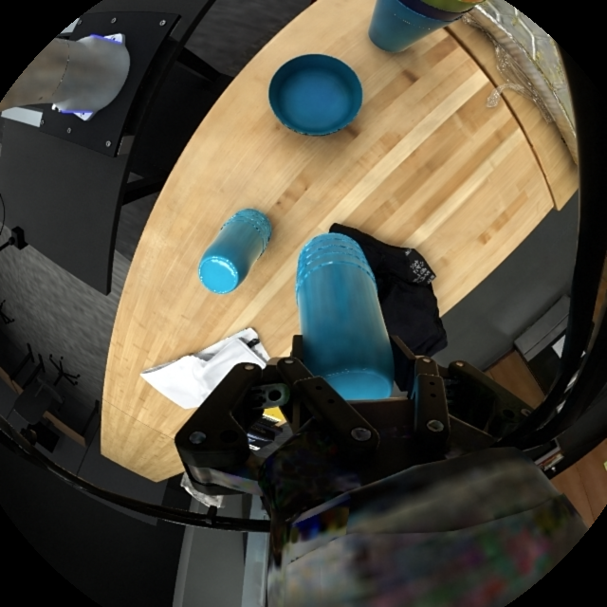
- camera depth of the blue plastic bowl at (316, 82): 25.5 centimeters
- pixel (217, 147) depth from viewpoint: 32.7 centimeters
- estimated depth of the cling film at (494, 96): 23.2 centimeters
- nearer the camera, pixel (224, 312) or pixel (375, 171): Pixel (375, 171)
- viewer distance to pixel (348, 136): 31.6 centimeters
